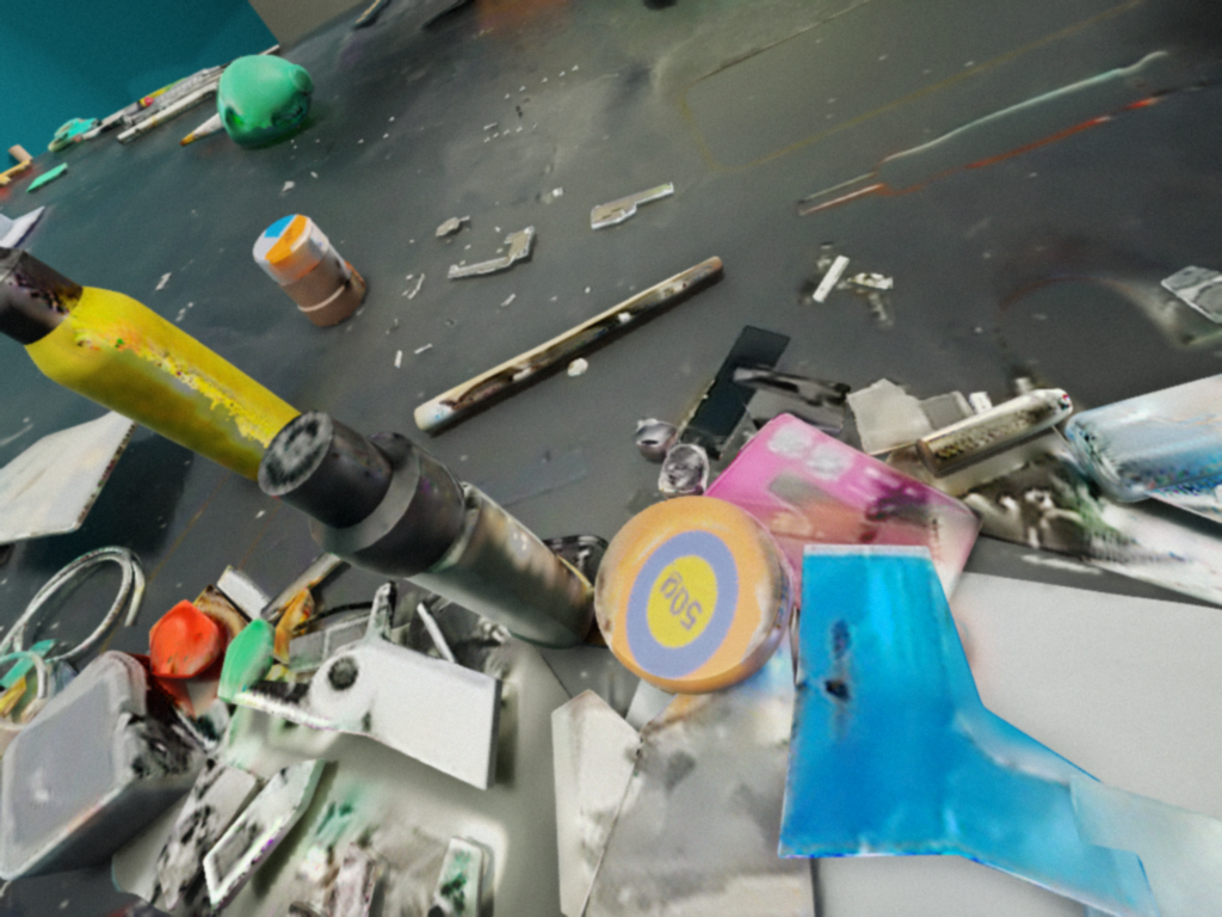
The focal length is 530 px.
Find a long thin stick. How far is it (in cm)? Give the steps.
Position in the image: (534, 358)
Edges: (416, 424), (721, 263)
Size in the image = sqrt((721 - 416)^2 + (424 - 263)^2) = 345 px
Actual size ≈ 12.8 cm
Distance = focal length * actual size / size in the image = 530 * 12.8 / 345 = 19.7 cm
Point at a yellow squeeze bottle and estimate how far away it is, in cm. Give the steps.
Position in the image: (124, 371)
Edges: (135, 422), (190, 336)
Size in the image = sqrt((190 - 135)^2 + (422 - 336)^2) = 102 px
Actual size ≈ 3.5 cm
Distance = focal length * actual size / size in the image = 530 * 3.5 / 102 = 18.2 cm
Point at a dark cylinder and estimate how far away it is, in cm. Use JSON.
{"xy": [352, 500], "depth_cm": 7.8}
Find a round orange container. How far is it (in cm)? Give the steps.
Position in the image: (699, 555)
Edges: (624, 665), (764, 525)
Size in the image = sqrt((764 - 624)^2 + (665 - 525)^2) = 198 px
Actual size ≈ 4.5 cm
Distance = focal length * actual size / size in the image = 530 * 4.5 / 198 = 12.0 cm
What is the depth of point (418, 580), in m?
0.102
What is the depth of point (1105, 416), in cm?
12.4
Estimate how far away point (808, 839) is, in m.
0.078
